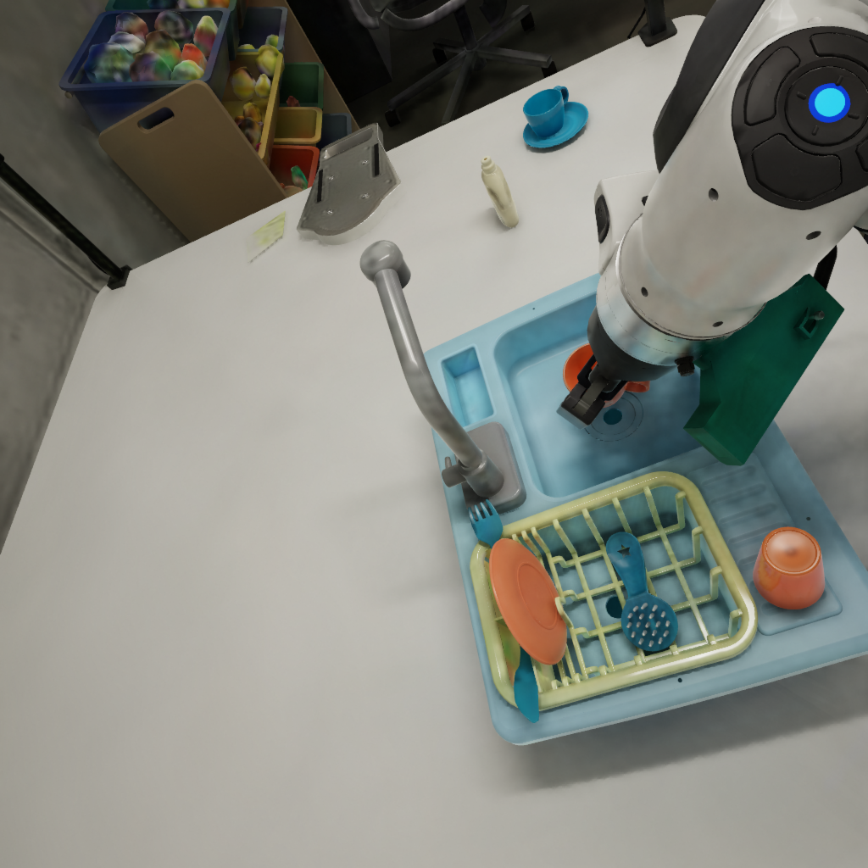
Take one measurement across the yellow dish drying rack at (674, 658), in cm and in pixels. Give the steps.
Actual span ~ 14.1 cm
Edges: (600, 490), (653, 678)
Span in the image = sqrt((653 - 600)**2 + (678 - 490)**2) = 195 px
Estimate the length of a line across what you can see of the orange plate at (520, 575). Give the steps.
Actual span ~ 9.7 cm
Edges: (498, 540), (558, 661)
Span in the image = sqrt((558 - 498)**2 + (661 - 540)**2) = 135 px
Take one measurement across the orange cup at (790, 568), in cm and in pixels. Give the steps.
Actual span ~ 4.1 cm
Edges: (753, 568), (823, 568)
Span in the image = 823 - 753 = 70 px
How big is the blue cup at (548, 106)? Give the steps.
Actual span ~ 6.4 cm
Edges: (540, 91), (560, 130)
Span in the image = sqrt((560 - 540)**2 + (130 - 91)**2) = 44 px
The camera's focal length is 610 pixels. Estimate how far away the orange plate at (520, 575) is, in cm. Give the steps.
Depth = focal length * actual span / span in the image = 610 * 9.7 / 135 = 43.8 cm
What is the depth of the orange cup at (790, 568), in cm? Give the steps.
Depth = focal length * actual span / span in the image = 610 * 4.1 / 70 = 35.7 cm
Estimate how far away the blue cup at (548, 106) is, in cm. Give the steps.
Depth = focal length * actual span / span in the image = 610 * 6.4 / 44 = 88.7 cm
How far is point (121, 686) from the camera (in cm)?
71.8
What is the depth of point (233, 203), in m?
1.521
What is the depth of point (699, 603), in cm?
46.4
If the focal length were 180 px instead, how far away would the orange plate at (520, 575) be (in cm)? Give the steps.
Depth = focal length * actual span / span in the image = 180 * 9.7 / 135 = 12.9 cm
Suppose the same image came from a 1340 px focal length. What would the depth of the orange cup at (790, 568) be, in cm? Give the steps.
Depth = focal length * actual span / span in the image = 1340 * 4.1 / 70 = 78.5 cm
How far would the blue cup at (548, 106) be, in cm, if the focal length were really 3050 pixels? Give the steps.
Depth = focal length * actual span / span in the image = 3050 * 6.4 / 44 = 443.6 cm
